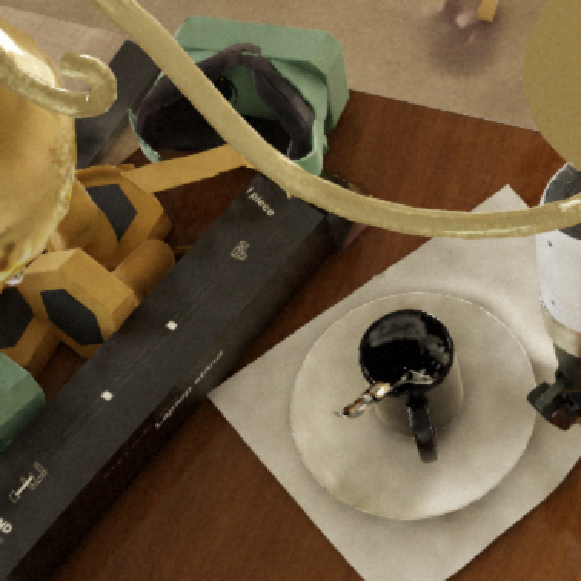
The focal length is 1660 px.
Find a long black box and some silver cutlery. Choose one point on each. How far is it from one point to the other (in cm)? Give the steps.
Long black box: at (145, 403), depth: about 145.6 cm
Silver cutlery: at (392, 378), depth: about 137.4 cm
Gap in the image plane: about 22.3 cm
Depth gap = 145.6 - 137.4 = 8.2 cm
Straight-line distance = sqrt(gap in the image plane^2 + depth gap^2) = sqrt(22.3^2 + 8.2^2) = 23.8 cm
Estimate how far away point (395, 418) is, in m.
1.438
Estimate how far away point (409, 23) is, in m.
2.666
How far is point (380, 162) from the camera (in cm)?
162.4
